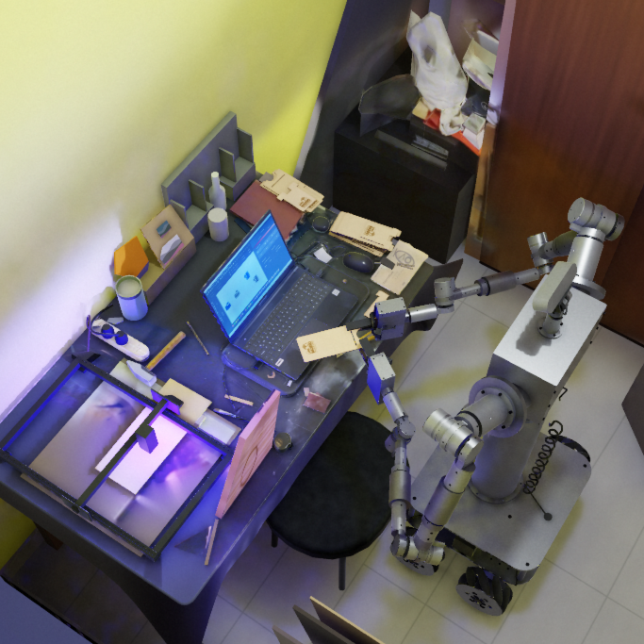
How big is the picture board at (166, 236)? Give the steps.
Real size ~ 14.2 cm
Edge pixels: (153, 217), (178, 253)
Size in the image = sqrt((178 - 153)**2 + (253 - 217)**2) = 44 px
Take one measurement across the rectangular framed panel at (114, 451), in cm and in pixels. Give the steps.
Real size ~ 43.4 cm
Edge pixels: (74, 513), (155, 391)
Size in the image = sqrt((155 - 74)**2 + (513 - 391)**2) = 146 px
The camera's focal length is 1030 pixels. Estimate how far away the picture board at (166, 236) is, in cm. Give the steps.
Depth = focal length * real size / size in the image = 1030 * 14.2 / 44 = 332.4 cm
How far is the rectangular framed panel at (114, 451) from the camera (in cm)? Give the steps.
Depth = focal length * real size / size in the image = 1030 * 43.4 / 146 = 306.2 cm
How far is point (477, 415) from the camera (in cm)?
254.5
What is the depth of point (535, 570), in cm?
346.9
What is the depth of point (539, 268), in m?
3.184
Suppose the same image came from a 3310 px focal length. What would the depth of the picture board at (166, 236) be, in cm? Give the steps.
Depth = focal length * real size / size in the image = 3310 * 14.2 / 44 = 1068.2 cm
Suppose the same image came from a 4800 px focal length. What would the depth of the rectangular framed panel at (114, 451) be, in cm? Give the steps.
Depth = focal length * real size / size in the image = 4800 * 43.4 / 146 = 1426.8 cm
